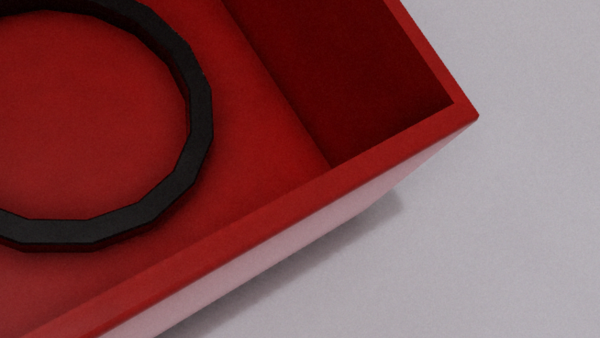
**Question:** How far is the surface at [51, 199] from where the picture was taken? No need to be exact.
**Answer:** Approx. 10 cm

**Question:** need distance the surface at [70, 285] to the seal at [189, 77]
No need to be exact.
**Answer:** Approx. 5 cm

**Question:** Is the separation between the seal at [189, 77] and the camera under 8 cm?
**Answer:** No

